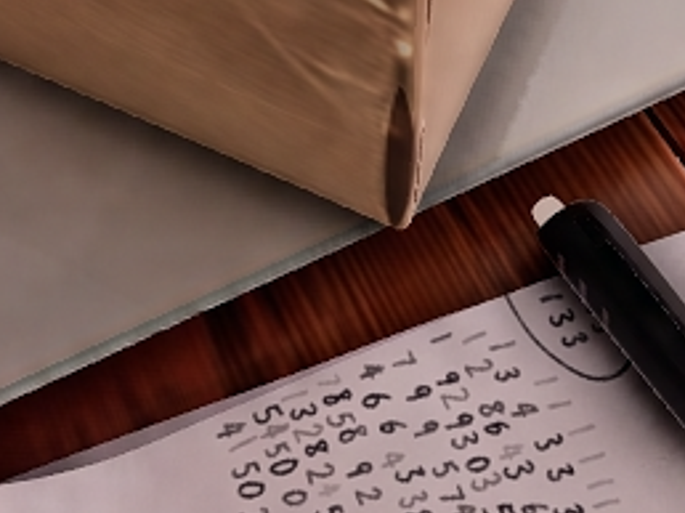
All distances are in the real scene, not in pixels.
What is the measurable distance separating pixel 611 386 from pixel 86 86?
0.375 feet

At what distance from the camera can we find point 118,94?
0.20m

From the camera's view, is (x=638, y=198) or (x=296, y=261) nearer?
(x=296, y=261)

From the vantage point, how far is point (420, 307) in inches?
8.33

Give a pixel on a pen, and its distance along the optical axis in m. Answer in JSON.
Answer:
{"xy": [625, 285], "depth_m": 0.196}

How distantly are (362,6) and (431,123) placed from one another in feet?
0.13

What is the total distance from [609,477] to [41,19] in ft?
0.42

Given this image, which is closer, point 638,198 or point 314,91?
point 314,91

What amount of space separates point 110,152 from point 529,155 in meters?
0.08

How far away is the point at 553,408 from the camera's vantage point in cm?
19.8

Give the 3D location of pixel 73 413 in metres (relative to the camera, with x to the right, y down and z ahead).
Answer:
(-0.051, 0.029, 0.204)

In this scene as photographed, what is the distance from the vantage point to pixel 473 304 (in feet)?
0.69

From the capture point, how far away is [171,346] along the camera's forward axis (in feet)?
0.69

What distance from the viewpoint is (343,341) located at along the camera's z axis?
20.9 centimetres

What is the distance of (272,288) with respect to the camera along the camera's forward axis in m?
0.21

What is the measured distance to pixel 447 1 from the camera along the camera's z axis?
5.54 inches

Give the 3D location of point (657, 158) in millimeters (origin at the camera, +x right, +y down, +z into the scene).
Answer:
(67, -21, 223)
